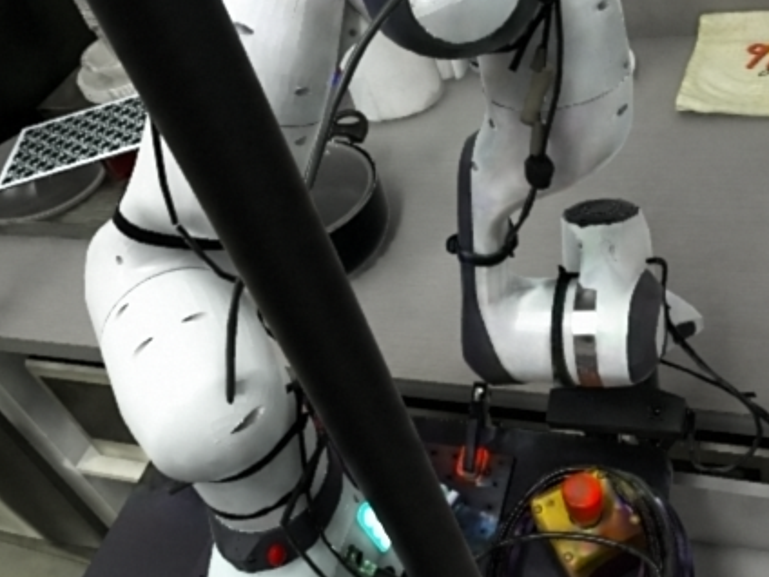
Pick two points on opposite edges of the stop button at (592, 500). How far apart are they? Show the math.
Physical size: about 6.2 cm
Endpoints: (587, 533), (598, 470)
Size in pixels = sqrt((598 - 587)^2 + (533 - 470)^2) = 64 px
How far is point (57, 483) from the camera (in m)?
1.873
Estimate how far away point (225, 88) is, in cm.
17.5
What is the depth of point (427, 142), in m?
1.468
